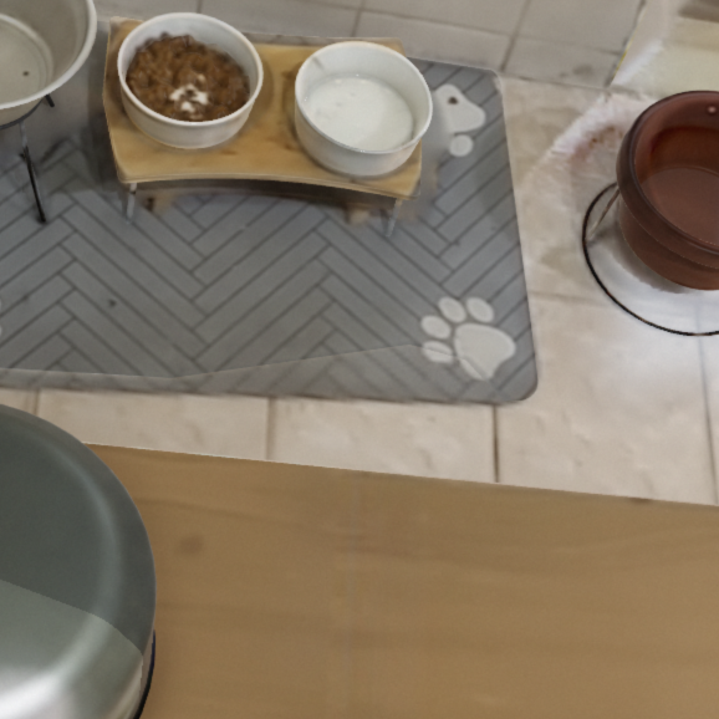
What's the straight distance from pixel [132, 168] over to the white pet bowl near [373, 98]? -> I'd say 0.24 meters.
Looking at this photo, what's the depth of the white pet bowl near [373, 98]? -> I'd say 1.52 meters.
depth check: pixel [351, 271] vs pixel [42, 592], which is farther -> My answer is pixel [351, 271].
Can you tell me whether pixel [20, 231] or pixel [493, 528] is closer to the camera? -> I'd say pixel [493, 528].
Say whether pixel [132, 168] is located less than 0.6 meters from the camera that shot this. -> No.
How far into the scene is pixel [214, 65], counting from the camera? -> The depth is 1.48 meters.
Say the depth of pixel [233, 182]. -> Estimated at 1.54 meters.
